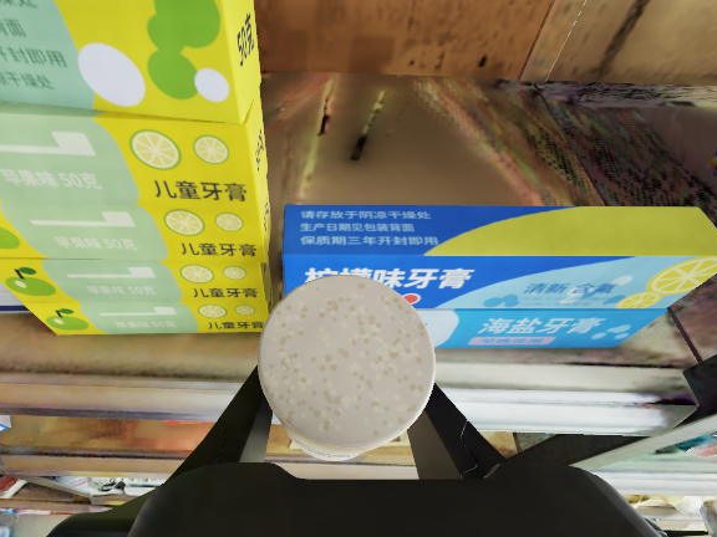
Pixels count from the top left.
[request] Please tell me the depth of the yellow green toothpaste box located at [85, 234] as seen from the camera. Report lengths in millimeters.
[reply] 167 mm.
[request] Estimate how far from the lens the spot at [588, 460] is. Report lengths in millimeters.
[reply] 370 mm.
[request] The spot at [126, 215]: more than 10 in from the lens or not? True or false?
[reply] False.
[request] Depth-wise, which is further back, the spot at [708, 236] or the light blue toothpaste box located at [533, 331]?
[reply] The light blue toothpaste box located at [533, 331].
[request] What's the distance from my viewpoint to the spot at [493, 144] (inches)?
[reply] 16.5 in.
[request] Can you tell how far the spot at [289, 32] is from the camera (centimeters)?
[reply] 44.3 cm.
